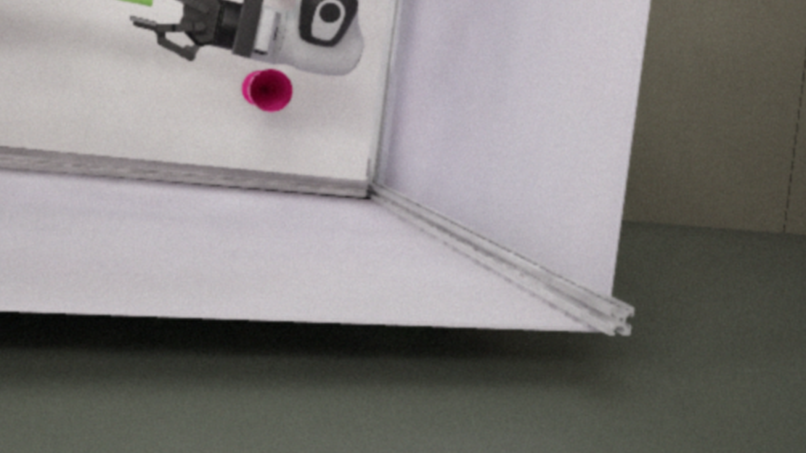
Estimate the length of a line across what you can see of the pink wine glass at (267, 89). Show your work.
Real size ≈ 8.4 cm
Endpoints: (267, 69), (267, 110)
Size in the image = 110 - 69 = 41 px
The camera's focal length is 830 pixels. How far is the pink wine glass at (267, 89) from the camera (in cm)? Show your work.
Depth = focal length · real size / size in the image = 830 · 8.4 / 41 = 170.0 cm
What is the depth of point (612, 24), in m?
1.073
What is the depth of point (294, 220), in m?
1.489
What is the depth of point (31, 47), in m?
1.620
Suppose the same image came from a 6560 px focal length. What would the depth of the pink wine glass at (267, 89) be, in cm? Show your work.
Depth = focal length · real size / size in the image = 6560 · 8.4 / 41 = 1344.0 cm
